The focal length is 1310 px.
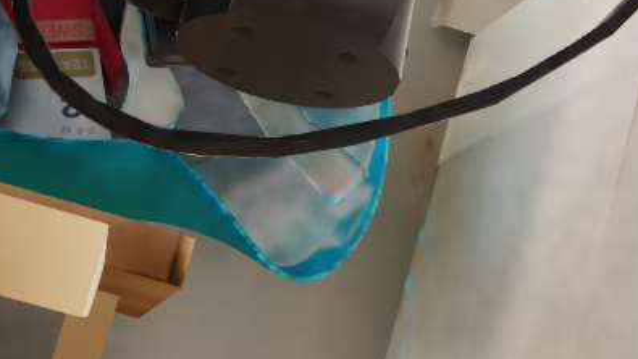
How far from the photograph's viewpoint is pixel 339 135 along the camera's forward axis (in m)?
0.398

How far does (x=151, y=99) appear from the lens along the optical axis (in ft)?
1.726

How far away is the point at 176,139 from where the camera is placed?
0.394 m

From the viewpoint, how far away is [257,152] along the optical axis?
0.396 m

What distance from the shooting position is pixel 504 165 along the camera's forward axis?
61.9cm

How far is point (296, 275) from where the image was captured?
0.529 metres

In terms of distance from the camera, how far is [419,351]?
0.676 meters

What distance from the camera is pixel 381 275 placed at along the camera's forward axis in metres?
0.753

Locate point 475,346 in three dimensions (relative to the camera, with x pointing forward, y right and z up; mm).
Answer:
(579, 70, -74)

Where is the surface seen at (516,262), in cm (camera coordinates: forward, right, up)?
(55.6, 8.4, -3.6)

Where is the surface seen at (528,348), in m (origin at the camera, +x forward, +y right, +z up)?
(0.507, 0.082, -0.066)

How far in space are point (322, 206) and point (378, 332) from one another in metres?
0.195

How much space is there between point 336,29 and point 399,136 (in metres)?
0.463

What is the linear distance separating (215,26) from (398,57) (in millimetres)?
45

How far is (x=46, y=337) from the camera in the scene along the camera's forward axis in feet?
2.361

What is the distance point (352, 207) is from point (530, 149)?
93mm
